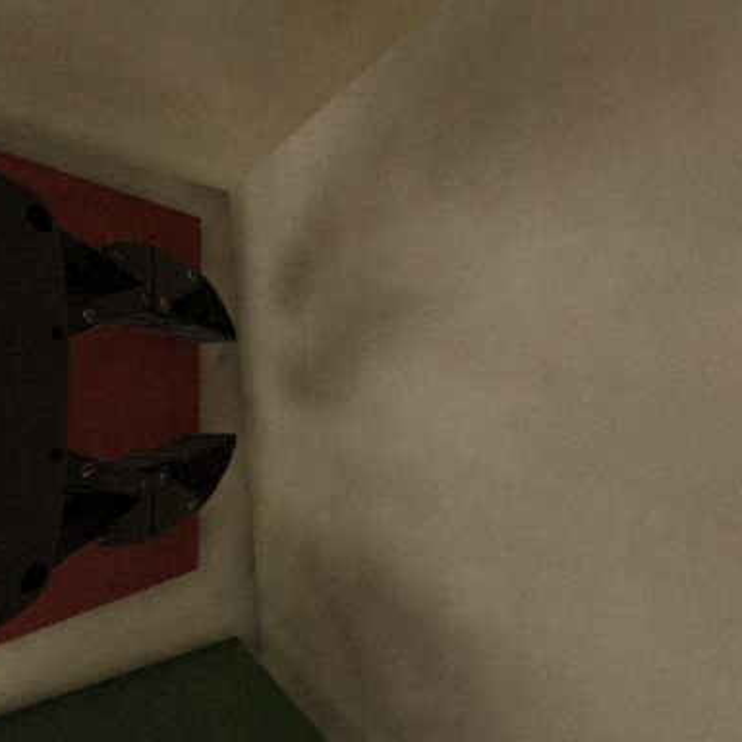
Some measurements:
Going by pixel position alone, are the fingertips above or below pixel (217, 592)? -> Above.
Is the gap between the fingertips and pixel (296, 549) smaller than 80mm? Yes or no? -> No.
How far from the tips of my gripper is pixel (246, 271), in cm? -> 11.6cm.
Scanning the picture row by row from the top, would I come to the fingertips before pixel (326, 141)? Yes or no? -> No.
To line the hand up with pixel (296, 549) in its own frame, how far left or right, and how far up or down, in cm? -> Right by 3.5cm; down by 11.5cm.
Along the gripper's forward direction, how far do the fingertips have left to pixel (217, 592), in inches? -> 2.8in.
